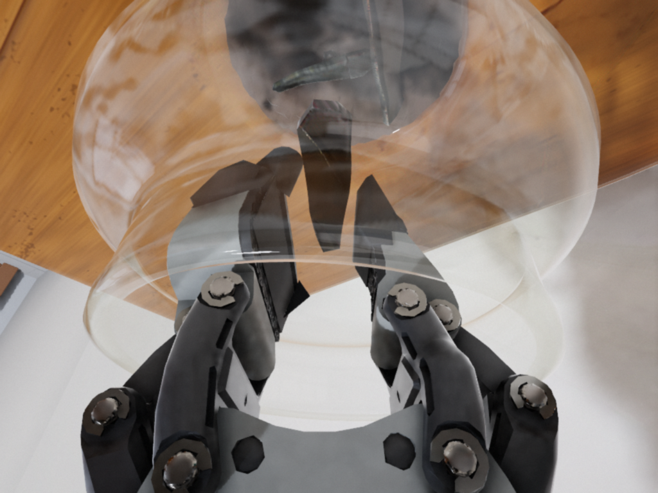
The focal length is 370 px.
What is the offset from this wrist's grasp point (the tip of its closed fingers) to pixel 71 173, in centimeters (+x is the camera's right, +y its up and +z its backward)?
(-19.2, 3.7, -14.7)

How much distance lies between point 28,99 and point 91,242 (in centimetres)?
15.5

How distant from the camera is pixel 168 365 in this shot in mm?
67

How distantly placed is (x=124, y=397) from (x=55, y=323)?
1482mm

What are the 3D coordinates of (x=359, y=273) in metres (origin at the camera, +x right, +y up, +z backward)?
(0.010, -0.009, -0.122)

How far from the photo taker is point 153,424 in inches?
3.03

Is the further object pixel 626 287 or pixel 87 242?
pixel 87 242

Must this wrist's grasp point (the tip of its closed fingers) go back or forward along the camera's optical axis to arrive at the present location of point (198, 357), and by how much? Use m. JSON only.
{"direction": "back", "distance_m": 0.063}

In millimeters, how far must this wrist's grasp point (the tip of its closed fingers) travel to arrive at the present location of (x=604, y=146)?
207

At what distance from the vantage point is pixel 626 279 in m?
0.254

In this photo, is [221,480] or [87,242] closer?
[221,480]

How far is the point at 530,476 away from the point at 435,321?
0.102 feet

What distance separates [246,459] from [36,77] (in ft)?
0.842

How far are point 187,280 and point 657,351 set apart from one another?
0.276m

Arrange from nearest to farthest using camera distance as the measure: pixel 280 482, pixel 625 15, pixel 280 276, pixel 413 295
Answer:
pixel 280 482, pixel 413 295, pixel 280 276, pixel 625 15

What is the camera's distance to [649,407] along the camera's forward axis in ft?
0.700

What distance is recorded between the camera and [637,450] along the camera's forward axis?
0.681 ft

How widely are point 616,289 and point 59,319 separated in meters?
1.494

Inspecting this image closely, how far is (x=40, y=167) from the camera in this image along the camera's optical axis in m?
0.273

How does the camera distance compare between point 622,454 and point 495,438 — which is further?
point 622,454

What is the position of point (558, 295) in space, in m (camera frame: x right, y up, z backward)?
(0.172, -0.037, -0.276)

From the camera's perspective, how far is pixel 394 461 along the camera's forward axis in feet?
0.205

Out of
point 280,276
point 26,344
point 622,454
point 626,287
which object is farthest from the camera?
point 26,344

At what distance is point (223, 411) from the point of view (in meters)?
0.068

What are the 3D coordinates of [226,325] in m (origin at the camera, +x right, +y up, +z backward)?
(-0.021, -0.016, -0.075)

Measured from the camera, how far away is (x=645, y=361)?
0.739 feet

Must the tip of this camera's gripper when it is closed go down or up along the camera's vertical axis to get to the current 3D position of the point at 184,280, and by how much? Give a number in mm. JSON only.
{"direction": "down", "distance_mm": 26}
